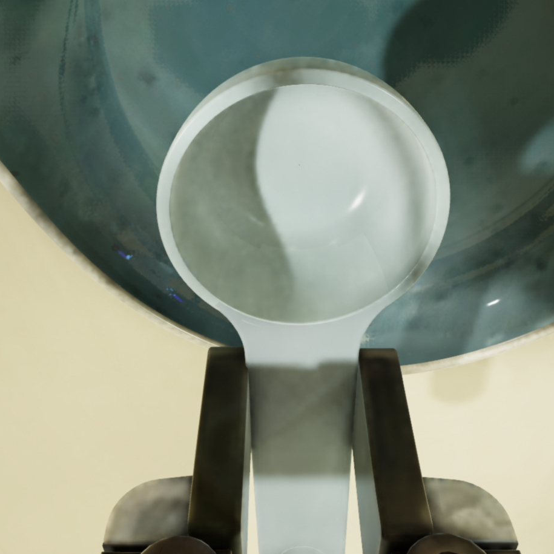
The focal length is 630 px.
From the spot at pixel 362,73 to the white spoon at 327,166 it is 1 in.
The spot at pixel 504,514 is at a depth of 3 in.
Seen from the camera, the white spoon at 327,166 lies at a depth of 4 in.
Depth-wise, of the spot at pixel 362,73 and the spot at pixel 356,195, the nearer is the spot at pixel 362,73.
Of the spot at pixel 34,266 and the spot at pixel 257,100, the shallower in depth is the spot at pixel 257,100.
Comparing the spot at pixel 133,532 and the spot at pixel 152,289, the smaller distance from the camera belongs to the spot at pixel 133,532.
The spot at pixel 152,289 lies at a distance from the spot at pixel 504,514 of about 4 in.
